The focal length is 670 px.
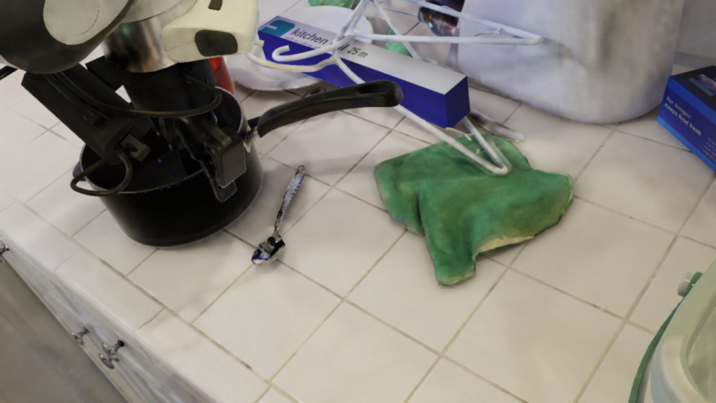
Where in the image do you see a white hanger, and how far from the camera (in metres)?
(459,147), 0.701 metres

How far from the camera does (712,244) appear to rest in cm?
60.2

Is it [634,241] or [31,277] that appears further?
[31,277]

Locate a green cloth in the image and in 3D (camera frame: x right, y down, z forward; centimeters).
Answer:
(491, 215), at (12.9, 1.3, 64.3)

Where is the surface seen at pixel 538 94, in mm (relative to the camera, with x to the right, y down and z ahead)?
(205, -122, 761)

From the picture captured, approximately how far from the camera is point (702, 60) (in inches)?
30.55

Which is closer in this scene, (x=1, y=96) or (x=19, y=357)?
(x=1, y=96)

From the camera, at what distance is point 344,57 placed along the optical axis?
805 millimetres

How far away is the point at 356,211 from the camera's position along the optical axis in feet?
2.347

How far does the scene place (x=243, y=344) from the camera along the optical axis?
24.43 inches

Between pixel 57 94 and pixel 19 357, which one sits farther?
pixel 19 357

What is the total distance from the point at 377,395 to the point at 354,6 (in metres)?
0.659

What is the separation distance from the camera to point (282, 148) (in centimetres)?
81.5

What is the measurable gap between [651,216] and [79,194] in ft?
2.139

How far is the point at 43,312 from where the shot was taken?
1273 mm

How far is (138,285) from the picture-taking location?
0.700 meters

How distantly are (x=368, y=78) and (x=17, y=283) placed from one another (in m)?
0.811

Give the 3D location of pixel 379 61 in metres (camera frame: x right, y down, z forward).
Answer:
(0.025, -0.164, 0.784)

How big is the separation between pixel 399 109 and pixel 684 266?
0.323 metres
